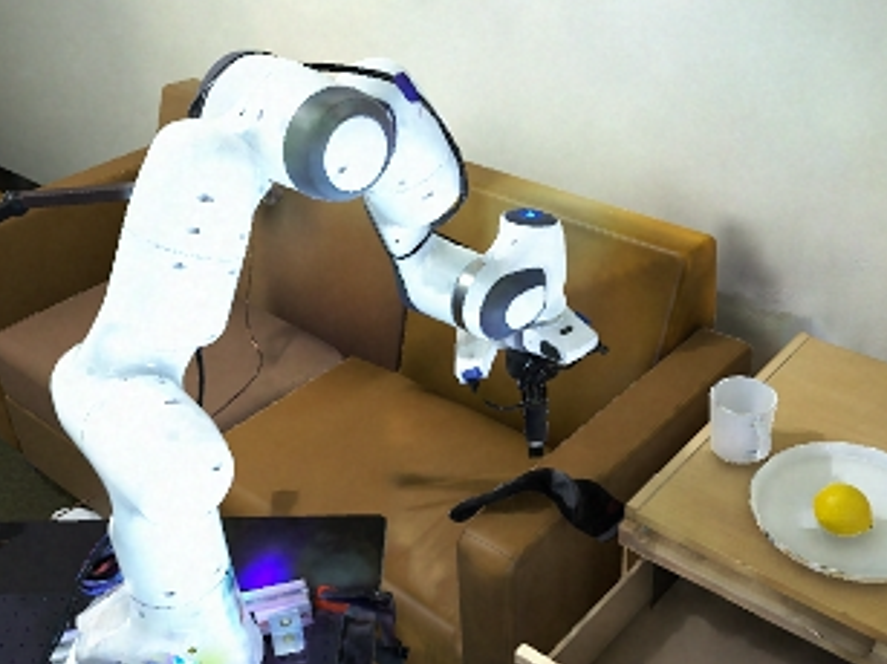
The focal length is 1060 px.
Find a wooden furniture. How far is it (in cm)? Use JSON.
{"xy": [859, 653], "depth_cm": 129.5}
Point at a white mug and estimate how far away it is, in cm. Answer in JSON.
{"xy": [741, 405], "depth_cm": 157.1}
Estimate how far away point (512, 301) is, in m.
1.256
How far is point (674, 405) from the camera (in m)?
1.734
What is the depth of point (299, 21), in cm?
258.5
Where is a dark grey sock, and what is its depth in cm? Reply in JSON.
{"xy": [593, 506], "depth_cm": 155.9}
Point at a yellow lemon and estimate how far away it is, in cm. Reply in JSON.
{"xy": [833, 509], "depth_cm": 137.2}
